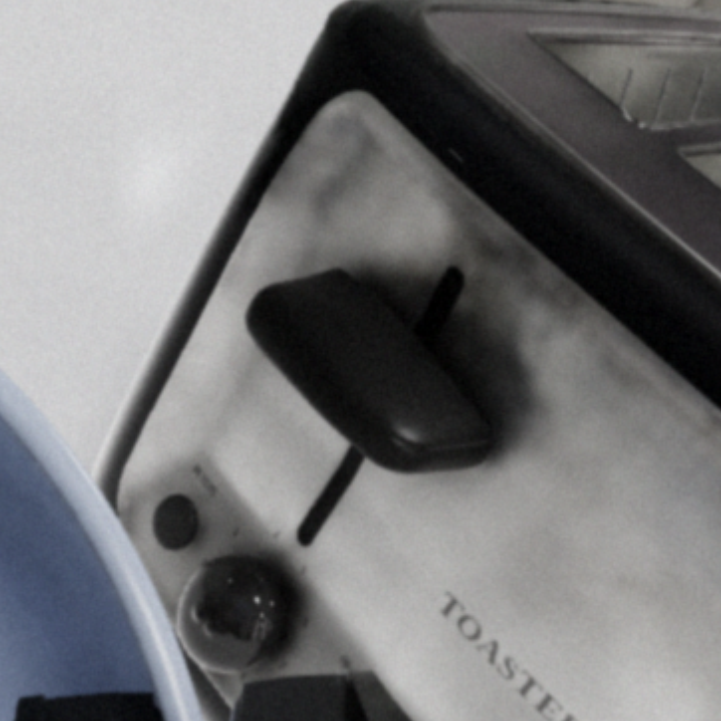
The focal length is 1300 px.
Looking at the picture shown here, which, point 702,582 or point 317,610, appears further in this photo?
point 317,610

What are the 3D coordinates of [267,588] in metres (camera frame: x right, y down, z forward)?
(-0.021, 0.051, 0.289)

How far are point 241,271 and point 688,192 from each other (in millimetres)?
93

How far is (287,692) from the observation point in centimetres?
11.4

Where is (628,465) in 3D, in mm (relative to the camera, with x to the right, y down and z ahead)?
(47, 18, 231)

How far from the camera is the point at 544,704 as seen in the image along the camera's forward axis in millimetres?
250

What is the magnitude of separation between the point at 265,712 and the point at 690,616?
134 millimetres

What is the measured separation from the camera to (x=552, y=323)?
0.24m

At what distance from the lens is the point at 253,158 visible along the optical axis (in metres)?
0.29

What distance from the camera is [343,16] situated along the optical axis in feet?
0.88

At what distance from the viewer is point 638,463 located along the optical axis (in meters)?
0.23

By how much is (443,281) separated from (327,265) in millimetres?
32

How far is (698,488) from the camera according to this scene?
223 mm

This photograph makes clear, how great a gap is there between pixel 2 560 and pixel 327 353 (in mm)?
107

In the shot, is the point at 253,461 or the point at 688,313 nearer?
the point at 688,313

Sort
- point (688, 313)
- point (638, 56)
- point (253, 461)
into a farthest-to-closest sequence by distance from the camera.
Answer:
1. point (638, 56)
2. point (253, 461)
3. point (688, 313)

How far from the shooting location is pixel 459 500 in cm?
25.6

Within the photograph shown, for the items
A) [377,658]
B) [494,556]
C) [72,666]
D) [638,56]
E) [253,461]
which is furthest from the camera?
[638,56]

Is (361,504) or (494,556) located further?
(361,504)

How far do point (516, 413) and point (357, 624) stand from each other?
0.07 metres

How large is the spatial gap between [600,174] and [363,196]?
4.9 cm

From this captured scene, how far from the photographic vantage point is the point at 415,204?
0.26 metres

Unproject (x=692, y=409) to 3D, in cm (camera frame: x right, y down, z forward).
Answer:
(5.3, 0.8, 21.4)
